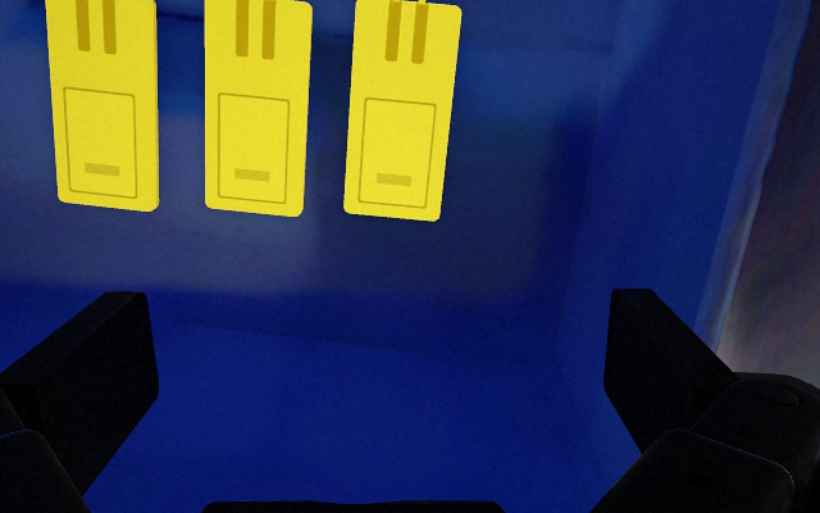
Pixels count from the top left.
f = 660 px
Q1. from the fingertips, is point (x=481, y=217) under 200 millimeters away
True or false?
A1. False.

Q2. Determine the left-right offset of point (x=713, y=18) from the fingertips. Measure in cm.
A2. right: 13.9

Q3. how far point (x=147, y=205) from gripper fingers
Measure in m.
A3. 0.375

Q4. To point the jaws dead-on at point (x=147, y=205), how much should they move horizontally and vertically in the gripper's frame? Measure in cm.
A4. left: 17.8 and down: 4.6

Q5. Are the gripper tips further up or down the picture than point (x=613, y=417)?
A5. Up.

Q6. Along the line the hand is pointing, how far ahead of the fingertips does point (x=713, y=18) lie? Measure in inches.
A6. 7.1

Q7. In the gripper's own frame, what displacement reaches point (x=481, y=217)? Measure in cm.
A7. right: 5.7, down: 5.6 and forward: 33.7

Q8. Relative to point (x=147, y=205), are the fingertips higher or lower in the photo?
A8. Lower.

